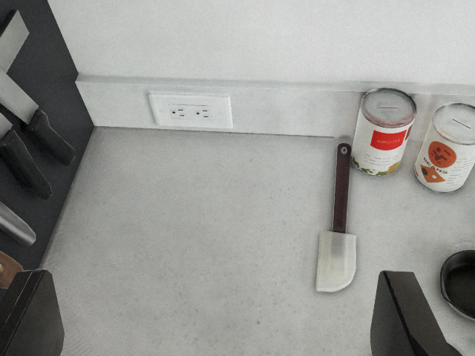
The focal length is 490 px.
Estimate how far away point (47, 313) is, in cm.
9.9
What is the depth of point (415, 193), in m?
0.713
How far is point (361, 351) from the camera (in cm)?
58.4
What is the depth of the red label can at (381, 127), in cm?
72.2
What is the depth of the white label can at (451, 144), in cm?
69.3
